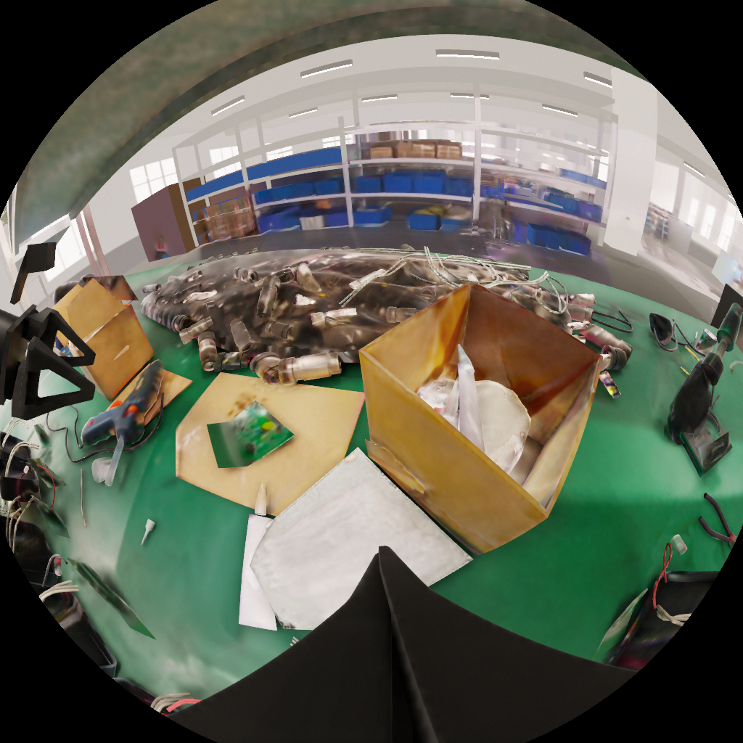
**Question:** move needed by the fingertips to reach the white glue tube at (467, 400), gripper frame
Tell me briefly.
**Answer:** Move 7.6 centimeters right, 3.3 centimeters up and 15.0 centimeters forward.

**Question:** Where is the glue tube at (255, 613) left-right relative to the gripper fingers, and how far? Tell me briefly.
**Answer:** 10.1 centimeters left or so.

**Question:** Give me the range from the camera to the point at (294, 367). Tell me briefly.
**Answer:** Depth: 35.8 centimeters.

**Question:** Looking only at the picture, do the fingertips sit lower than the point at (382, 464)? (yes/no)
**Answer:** Yes.

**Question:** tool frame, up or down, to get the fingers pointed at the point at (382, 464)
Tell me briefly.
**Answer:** It's down in the gripper's frame.

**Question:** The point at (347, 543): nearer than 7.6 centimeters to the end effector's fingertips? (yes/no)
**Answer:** No

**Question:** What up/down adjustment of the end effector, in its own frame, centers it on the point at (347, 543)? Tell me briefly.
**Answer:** It's 8.0 centimeters down in the gripper's frame.

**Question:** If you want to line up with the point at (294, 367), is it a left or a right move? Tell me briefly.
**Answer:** It's left for the point at (294, 367).

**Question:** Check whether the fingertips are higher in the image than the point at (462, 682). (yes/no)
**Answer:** Yes.

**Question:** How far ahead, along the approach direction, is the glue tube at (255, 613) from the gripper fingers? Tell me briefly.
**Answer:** 8.4 centimeters ahead.

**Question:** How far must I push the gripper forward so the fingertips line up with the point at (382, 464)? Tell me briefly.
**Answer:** About 14.9 centimeters along the axis.

